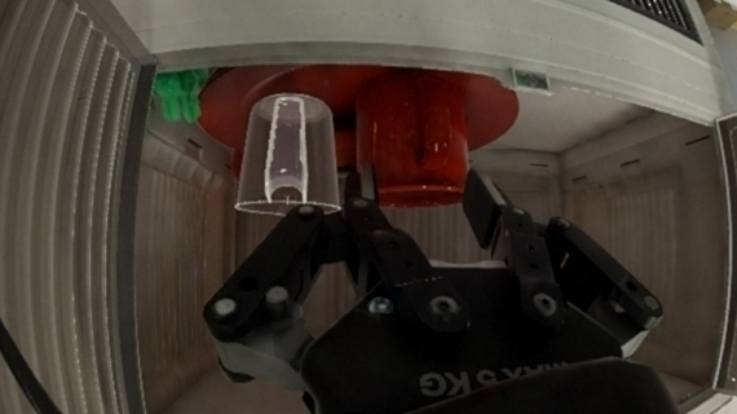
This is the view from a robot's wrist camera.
Q1. Align with the clear cup located at column 285, row 181: left or right?
(A) right
(B) left
A1. B

Q2. Is point column 393, row 14 less than 200 millimeters from where the fingers end?
(A) Yes
(B) No
A2. A

Q3. The gripper tips — how far from point column 225, row 166?
(A) 2819 millimeters
(B) 266 millimeters
(C) 1284 millimeters
(D) 585 millimeters
A3. B

Q4. Sideways, where's point column 225, row 123 compared to the fingertips?
(A) right by 136 millimeters
(B) left by 136 millimeters
A4. B

Q5. What's the along-axis gap between the gripper tips and the clear cup located at column 285, row 181?
(A) 35 millimeters
(B) 72 millimeters
(C) 50 millimeters
A5. C

Q6. depth from camera for point column 225, row 123
(A) 403 millimeters
(B) 274 millimeters
A6. B

